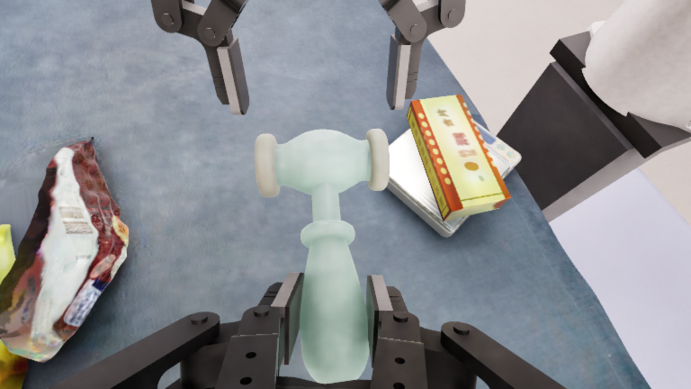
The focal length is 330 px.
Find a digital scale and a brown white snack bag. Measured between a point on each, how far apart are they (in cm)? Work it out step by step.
Digital scale: pixel (409, 174), depth ≈ 31.6 cm
Brown white snack bag: pixel (55, 266), depth ≈ 22.9 cm
Gap in the image plane ≈ 27.0 cm
Depth gap = 31.6 - 22.9 = 8.7 cm
Distance = √(gap in the image plane² + depth gap²) = √(27.0² + 8.7²) = 28.4 cm
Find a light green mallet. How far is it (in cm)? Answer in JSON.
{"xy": [339, 169], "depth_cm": 16.8}
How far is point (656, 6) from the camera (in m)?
0.318
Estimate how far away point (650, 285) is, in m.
0.691
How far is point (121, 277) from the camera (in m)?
0.281
